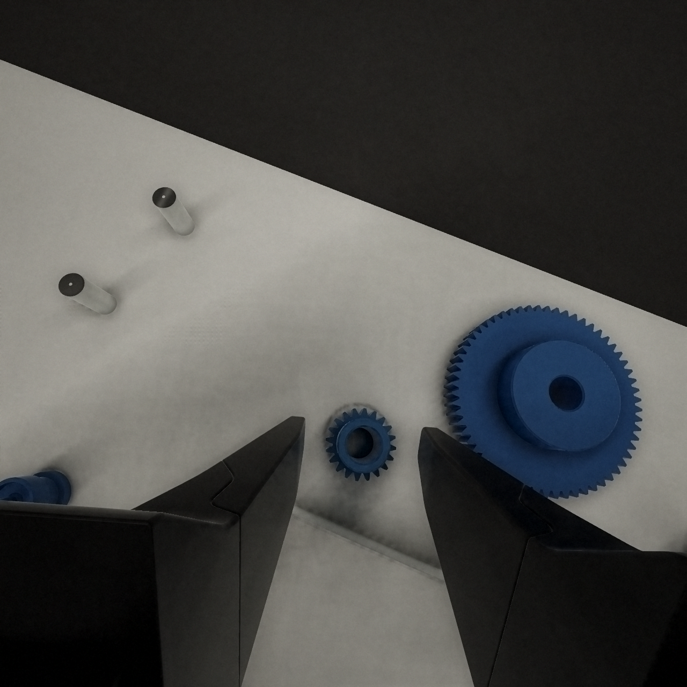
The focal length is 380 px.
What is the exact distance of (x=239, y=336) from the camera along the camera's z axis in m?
0.136

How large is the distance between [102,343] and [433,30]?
7.96 inches

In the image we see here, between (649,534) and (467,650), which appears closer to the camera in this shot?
(467,650)

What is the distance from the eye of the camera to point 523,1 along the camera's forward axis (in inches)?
7.42

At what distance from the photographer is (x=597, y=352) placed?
12.9 centimetres

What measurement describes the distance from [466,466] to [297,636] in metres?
0.070

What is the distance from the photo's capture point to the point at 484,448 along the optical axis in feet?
0.394

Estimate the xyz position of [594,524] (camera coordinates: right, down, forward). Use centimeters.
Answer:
(8.3, 5.9, 12.5)

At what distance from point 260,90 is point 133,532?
0.622 ft

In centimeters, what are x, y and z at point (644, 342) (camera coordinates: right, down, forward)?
(11.1, 0.0, 14.1)

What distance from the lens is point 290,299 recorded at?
5.49 inches

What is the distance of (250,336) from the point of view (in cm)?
13.6

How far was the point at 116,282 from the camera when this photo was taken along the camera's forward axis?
0.455 ft

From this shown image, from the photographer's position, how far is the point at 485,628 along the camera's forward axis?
66 millimetres

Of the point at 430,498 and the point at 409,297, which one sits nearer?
the point at 430,498

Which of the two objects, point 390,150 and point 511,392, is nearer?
point 511,392

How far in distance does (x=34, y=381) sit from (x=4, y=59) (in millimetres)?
152
